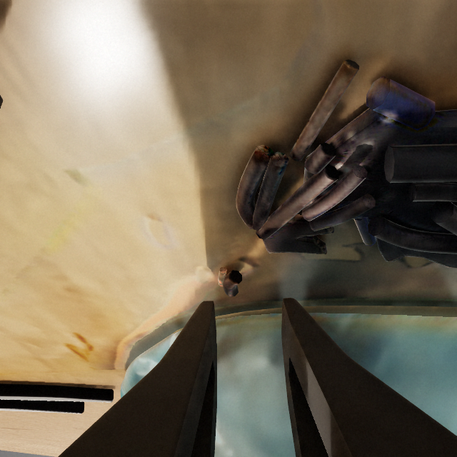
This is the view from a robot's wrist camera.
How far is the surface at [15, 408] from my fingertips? About 19 cm.
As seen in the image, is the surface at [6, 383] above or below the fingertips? Below.
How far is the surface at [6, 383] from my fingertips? About 16 cm.
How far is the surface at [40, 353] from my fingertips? About 10 cm.
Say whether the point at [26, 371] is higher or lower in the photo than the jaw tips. Lower.
